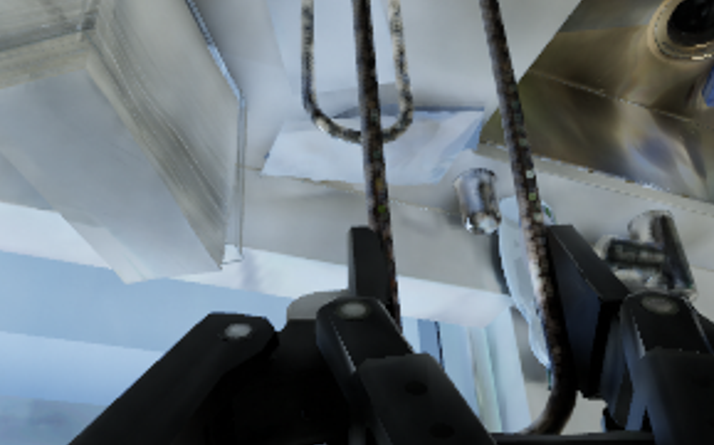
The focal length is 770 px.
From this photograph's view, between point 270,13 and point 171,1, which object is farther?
point 270,13

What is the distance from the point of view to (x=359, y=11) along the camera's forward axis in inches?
8.06

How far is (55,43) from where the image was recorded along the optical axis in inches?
18.94

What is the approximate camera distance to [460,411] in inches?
3.61

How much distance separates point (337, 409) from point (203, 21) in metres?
0.58

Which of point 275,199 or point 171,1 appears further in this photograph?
point 275,199

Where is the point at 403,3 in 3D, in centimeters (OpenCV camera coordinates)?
(3.9, -18.2, 65.5)

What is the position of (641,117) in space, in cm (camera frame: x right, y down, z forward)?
(36.6, -13.4, 99.4)

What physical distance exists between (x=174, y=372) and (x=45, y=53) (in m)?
0.42

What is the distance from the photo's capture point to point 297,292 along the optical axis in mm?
820

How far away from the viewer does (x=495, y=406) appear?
33.48 inches

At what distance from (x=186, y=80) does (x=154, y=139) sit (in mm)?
93

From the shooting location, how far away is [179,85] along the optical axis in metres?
0.60

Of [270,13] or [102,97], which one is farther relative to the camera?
[270,13]

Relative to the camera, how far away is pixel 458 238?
0.87 meters

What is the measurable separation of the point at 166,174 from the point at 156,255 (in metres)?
0.09

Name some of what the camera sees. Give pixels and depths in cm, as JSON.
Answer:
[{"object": "black wire paper towel holder", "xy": [381, 218], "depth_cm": 16.4}, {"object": "chrome tap", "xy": [663, 245], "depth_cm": 88.1}]

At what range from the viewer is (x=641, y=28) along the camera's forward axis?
2.997 feet
